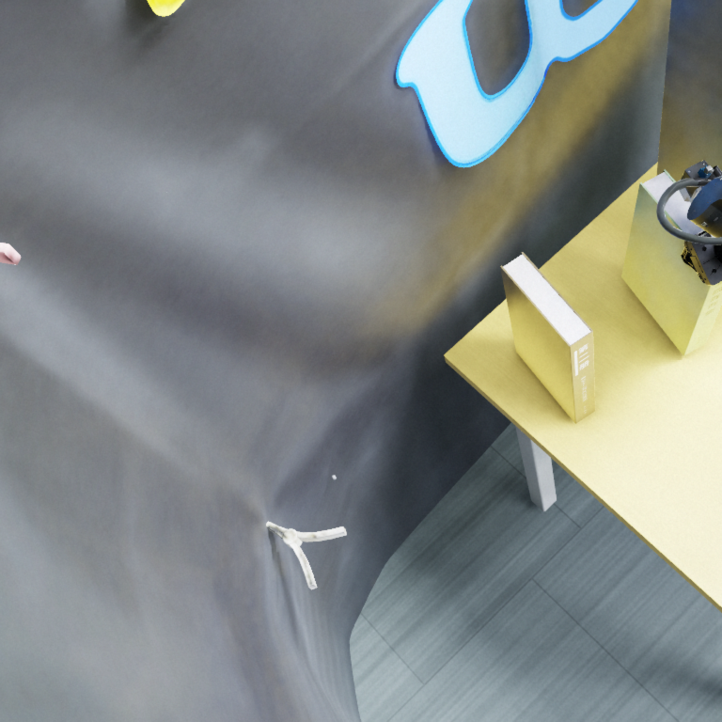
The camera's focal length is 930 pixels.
The brown book seen at 564,355 nearer to the lens than point 566,485? Write 1 for yes and 0 for no. 1
How far is point 385,418 away from the brown book seen at 564,355 (metres)? Round it. I get 0.5 meters.
Now find how far point 478,649 is from point 566,485. Use metres. Round it. Around 0.4 meters.
Give me the range from the camera to point 428,514. Use metres. Round it. Approximately 2.2 meters.
Who is nearer to the camera, point 478,649 or point 385,418? Going with point 385,418.
Camera distance of point 443,619 (metres)? Round it. Somewhere near 2.1 meters.
Check whether point 411,698 lies at a greater depth than point 139,670. Write 1 for yes and 0 for no. 1
